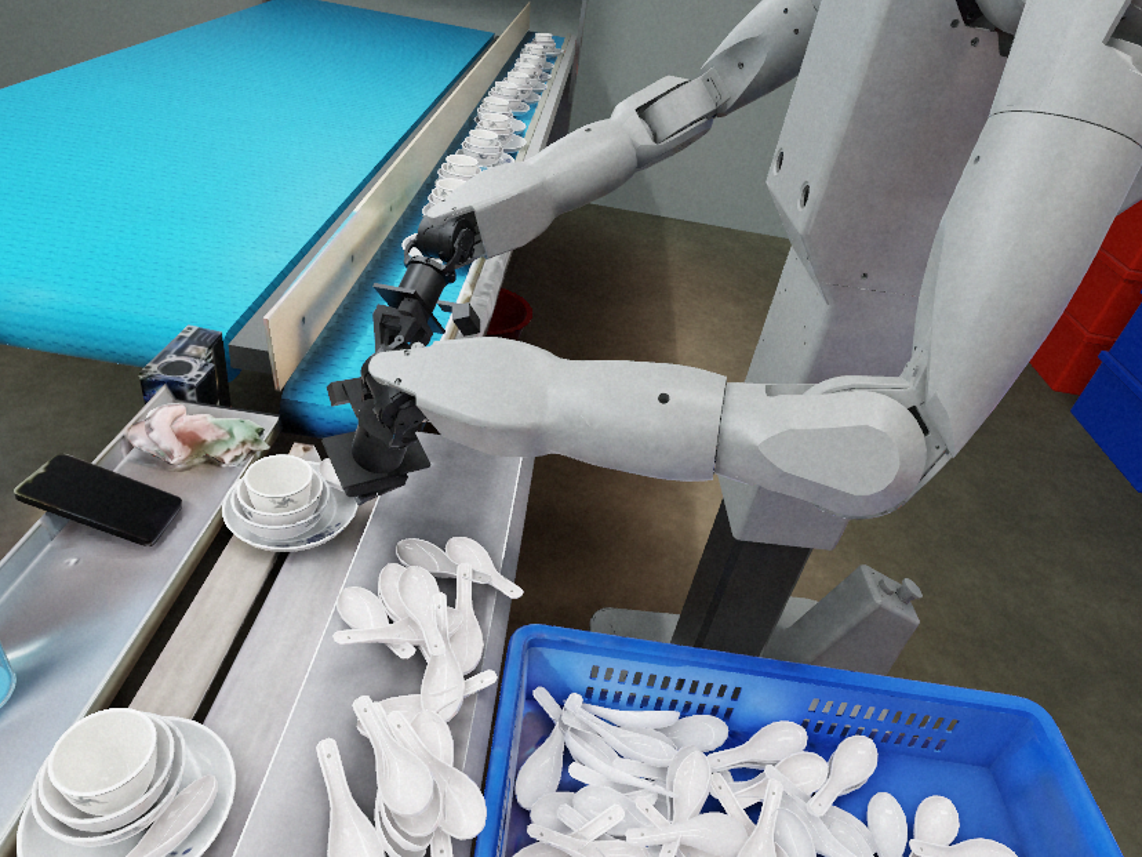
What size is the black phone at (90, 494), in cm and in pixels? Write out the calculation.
Physical span ≈ 15.4 cm
Edges: (31, 473), (169, 523)
Apparent span = √((169 − 31)² + (523 − 473)²) = 147 px
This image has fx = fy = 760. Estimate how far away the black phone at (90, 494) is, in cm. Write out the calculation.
Depth = focal length × physical span / apparent span = 760 × 15.4 / 147 = 79.6 cm
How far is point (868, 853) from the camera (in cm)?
74.7
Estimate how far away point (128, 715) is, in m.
0.624
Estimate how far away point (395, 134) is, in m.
2.234
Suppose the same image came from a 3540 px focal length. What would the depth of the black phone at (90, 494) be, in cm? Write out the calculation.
Depth = focal length × physical span / apparent span = 3540 × 15.4 / 147 = 370.9 cm
